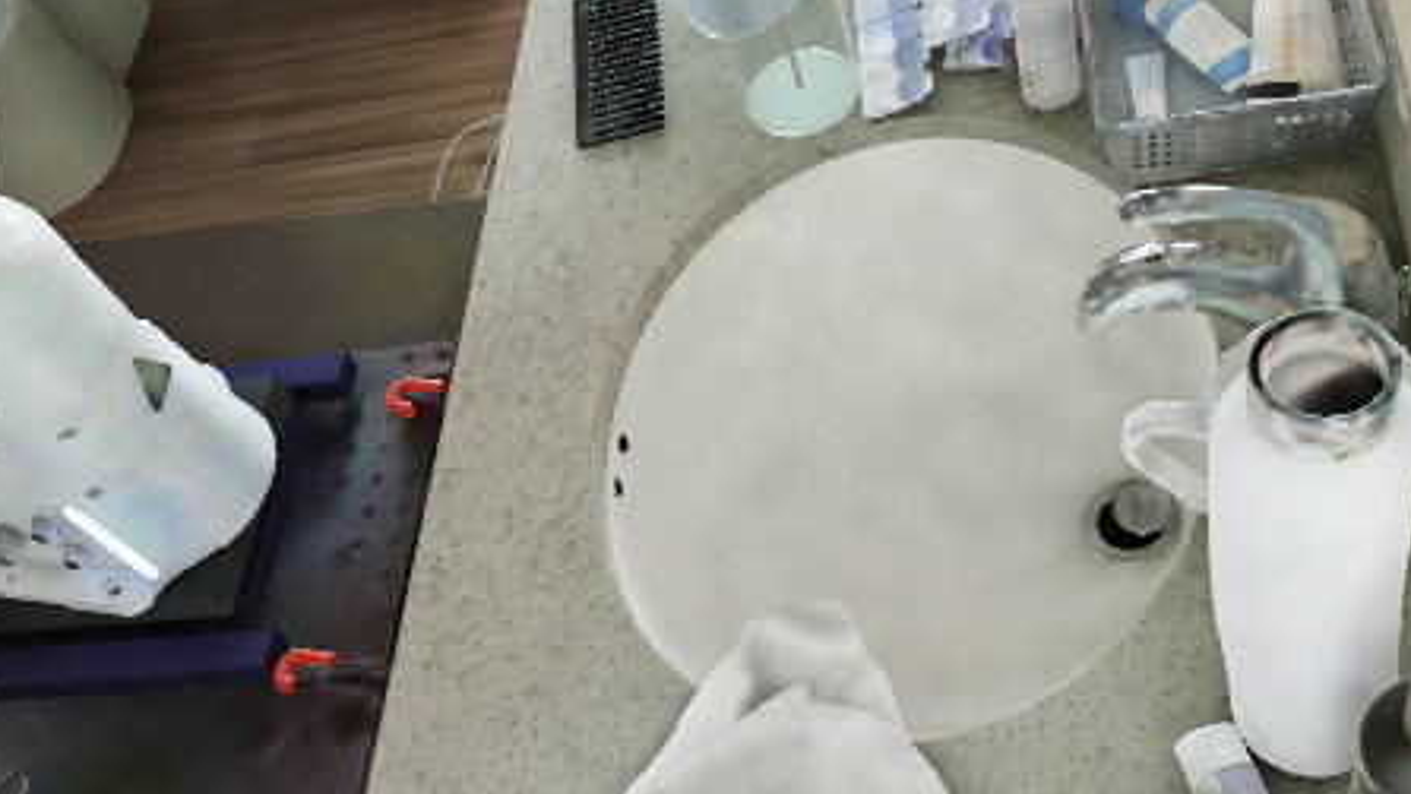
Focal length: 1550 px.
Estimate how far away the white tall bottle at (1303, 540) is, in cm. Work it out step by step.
Real span ≈ 7.0 cm
Edges: (1208, 540), (1410, 540)
Span in pixels = 1410 − 1208 = 202 px
Distance = focal length × real span / span in pixels = 1550 × 7.0 / 202 = 53.7 cm
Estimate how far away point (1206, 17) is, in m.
0.92
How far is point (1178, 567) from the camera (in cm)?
75.8
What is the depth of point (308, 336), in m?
1.14
